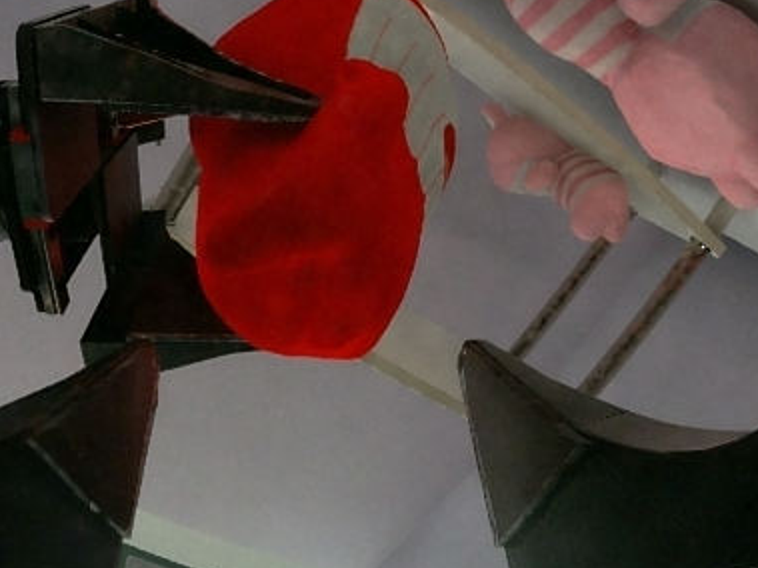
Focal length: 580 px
Q: Give the straight-line distance between the pink stuffed toy near (729,83) and the tool tip. I need it in centimetres. Roughly is fine.
A: 21
Q: How far forward, along the gripper's axis, is the spot at pixel (381,51) from the tips of the jaws (centimetres)? Roughly is fine.
A: 9
Q: Compared with the jaws, is the spot at pixel (381,51) on the left or the right?
A: right
